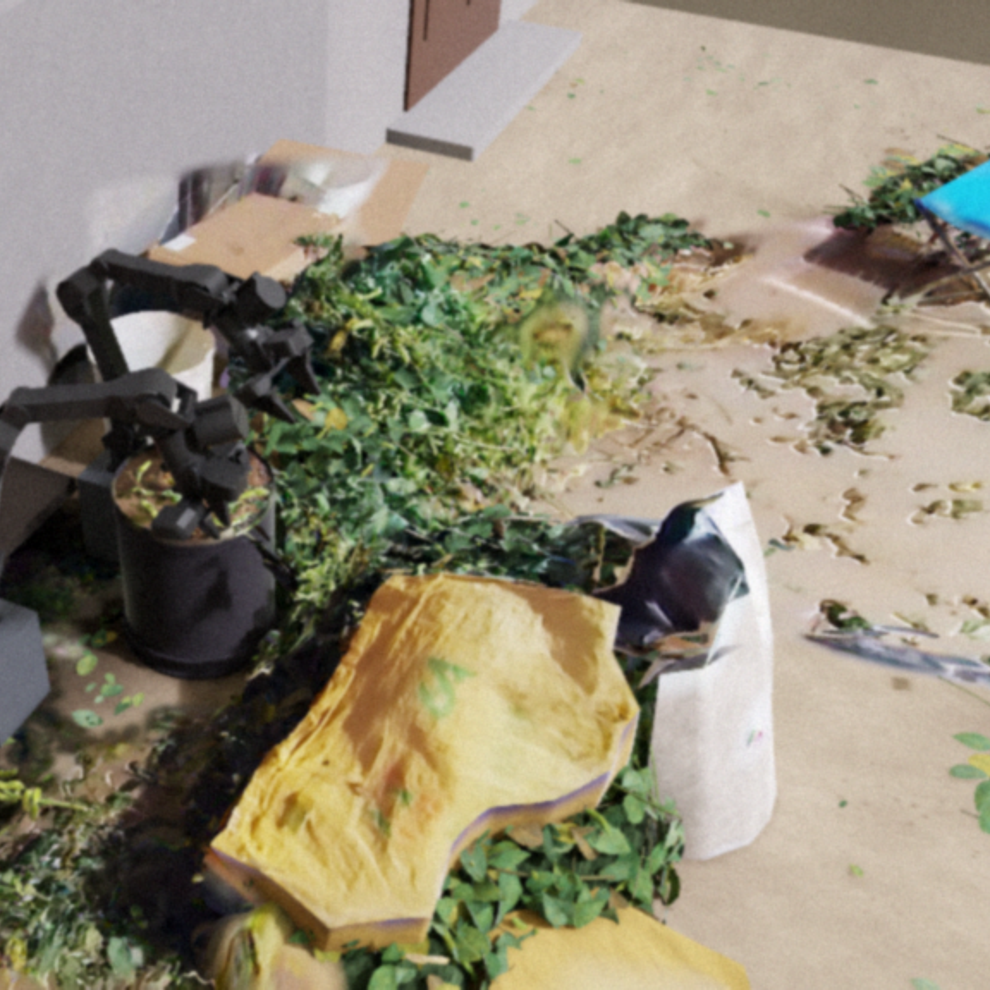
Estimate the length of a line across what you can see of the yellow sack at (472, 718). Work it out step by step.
Physical size ≈ 58.2 cm
Opposite edges: (317, 946), (561, 589)
Apparent size = √((561 − 317)² + (946 − 589)²) = 432 px
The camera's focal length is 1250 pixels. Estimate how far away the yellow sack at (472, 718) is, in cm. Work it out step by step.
Depth = focal length × physical size ÷ apparent size = 1250 × 58.2 ÷ 432 = 168.4 cm
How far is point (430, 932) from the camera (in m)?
1.66
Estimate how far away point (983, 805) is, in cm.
203.3
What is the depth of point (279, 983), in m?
1.65
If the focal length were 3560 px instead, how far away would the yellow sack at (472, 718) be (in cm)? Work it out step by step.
Depth = focal length × physical size ÷ apparent size = 3560 × 58.2 ÷ 432 = 479.6 cm
